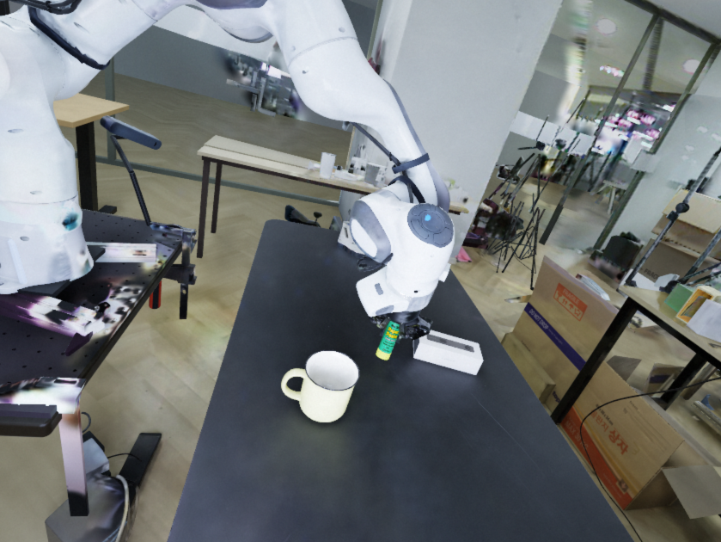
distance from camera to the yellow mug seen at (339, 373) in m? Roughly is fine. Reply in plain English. 0.69 meters.
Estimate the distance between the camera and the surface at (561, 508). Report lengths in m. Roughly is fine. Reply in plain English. Roughly 0.61 meters from the viewpoint.
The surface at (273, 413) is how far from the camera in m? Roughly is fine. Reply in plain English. It's about 0.64 meters away.
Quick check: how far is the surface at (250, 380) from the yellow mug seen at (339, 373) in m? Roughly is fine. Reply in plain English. ~0.16 meters
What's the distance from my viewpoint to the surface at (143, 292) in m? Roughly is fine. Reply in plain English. Close to 0.73 meters.
